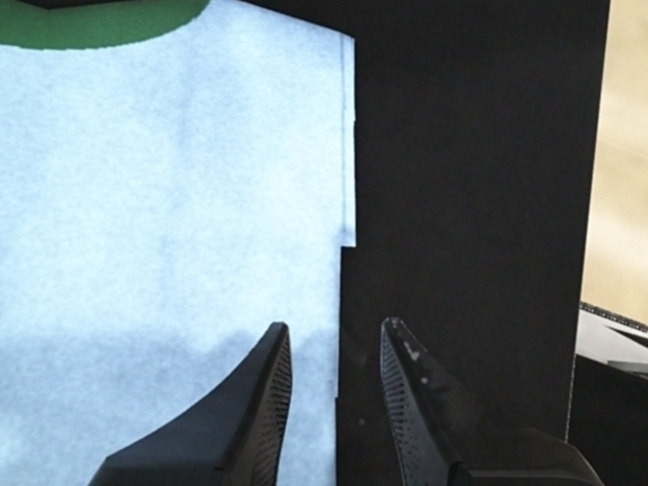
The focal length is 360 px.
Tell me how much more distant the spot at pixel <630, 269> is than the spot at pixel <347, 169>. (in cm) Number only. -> 86.8
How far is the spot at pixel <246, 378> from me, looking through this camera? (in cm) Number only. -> 8.5
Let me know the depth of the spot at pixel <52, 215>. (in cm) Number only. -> 15.5
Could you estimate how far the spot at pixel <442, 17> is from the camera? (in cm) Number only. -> 22.1
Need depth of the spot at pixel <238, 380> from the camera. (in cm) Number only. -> 8.5
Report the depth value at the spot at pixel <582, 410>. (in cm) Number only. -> 48.7
